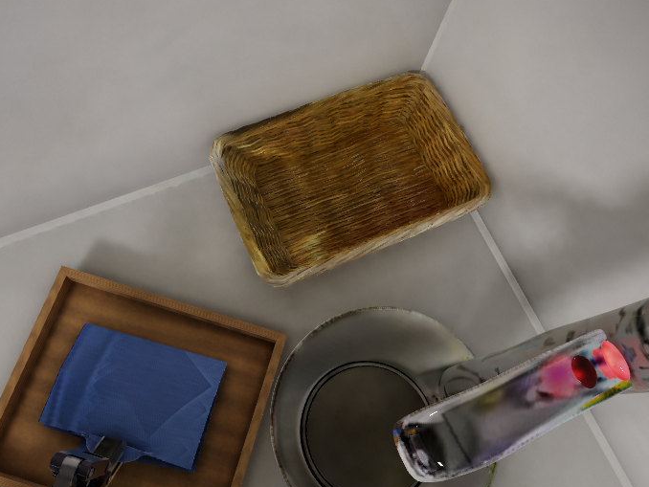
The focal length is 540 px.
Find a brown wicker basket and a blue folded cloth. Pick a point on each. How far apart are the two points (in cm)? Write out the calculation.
Brown wicker basket: at (399, 148), depth ≈ 60.5 cm
Blue folded cloth: at (94, 376), depth ≈ 47.8 cm
Offset in the image plane ≈ 36.7 cm
Depth offset = 60.5 − 47.8 = 12.7 cm
Distance = √(offset in the image plane² + depth offset²) = √(36.7² + 12.7²) = 38.8 cm
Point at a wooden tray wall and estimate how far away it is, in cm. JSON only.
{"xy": [106, 284], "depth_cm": 50.6}
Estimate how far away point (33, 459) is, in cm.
47.1
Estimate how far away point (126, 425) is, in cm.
46.8
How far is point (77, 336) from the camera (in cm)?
50.6
